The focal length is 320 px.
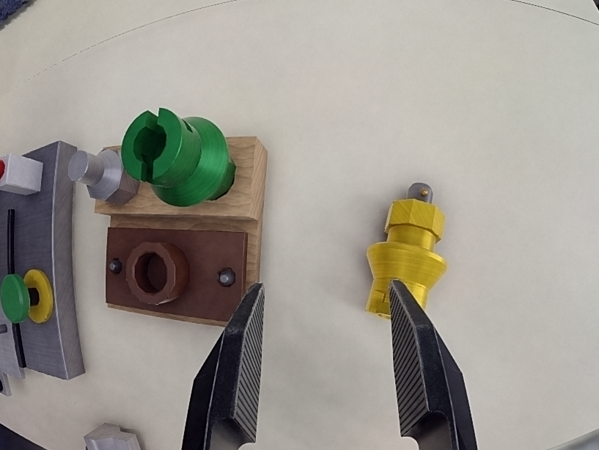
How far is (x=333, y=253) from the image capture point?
18.8 centimetres

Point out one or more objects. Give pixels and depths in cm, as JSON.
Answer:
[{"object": "green flanged cylinder", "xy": [184, 175], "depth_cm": 12.4}, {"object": "grey hexagonal plug", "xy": [103, 174], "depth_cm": 15.2}, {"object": "brown plate", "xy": [186, 271], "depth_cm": 17.7}, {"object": "yellow stepped cylinder", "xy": [400, 258], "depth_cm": 14.3}]

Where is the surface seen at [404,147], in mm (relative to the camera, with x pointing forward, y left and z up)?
(188, -65, 49)

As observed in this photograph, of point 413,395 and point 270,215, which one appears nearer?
point 413,395

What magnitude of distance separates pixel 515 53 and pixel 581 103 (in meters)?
0.068

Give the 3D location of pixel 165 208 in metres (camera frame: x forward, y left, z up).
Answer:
(0.175, 0.078, 0.010)

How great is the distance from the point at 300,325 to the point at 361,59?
0.591 ft

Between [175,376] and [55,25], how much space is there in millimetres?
411

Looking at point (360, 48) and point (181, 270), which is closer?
point (181, 270)

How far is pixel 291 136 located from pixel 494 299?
16.6cm

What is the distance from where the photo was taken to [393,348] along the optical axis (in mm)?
104

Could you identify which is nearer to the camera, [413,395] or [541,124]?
[413,395]

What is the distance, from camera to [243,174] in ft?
0.559

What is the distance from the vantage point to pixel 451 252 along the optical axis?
17.8cm

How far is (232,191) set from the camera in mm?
170

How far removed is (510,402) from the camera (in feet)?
0.531

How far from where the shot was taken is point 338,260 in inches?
7.38

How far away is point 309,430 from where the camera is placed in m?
0.180
